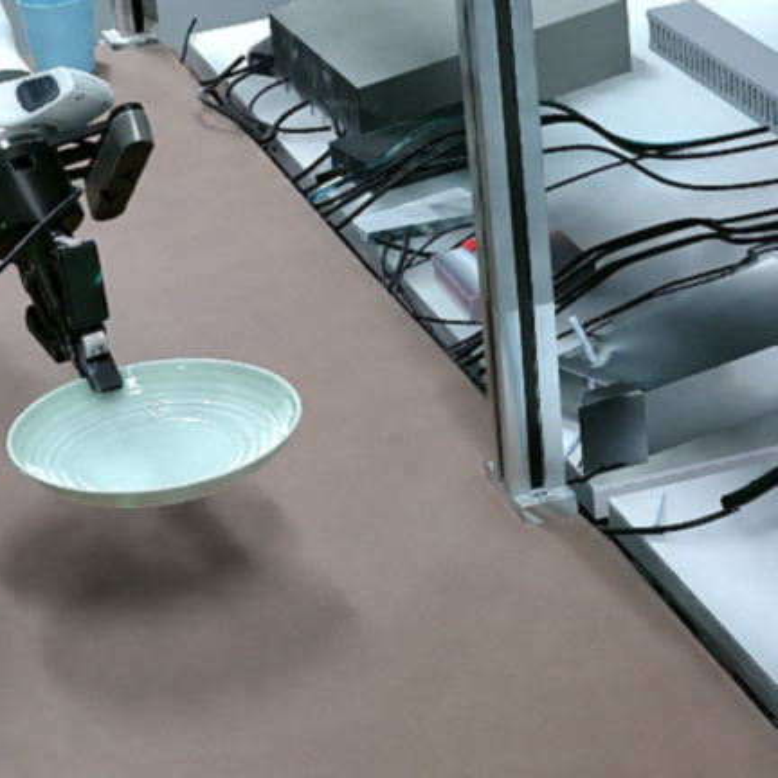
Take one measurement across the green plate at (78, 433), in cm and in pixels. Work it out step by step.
Actual size ≈ 19.6 cm
Edges: (9, 454), (300, 412)
Apparent size = √((300 - 9)² + (454 - 412)²) = 294 px
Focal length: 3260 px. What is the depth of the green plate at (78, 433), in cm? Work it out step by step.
Distance from the camera = focal length · actual size / apparent size = 3260 · 19.6 / 294 = 217.3 cm
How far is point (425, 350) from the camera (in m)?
2.51
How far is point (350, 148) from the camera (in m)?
2.89
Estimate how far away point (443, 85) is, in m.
2.95
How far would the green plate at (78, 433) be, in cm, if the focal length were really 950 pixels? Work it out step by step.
Distance from the camera = focal length · actual size / apparent size = 950 · 19.6 / 294 = 63.3 cm
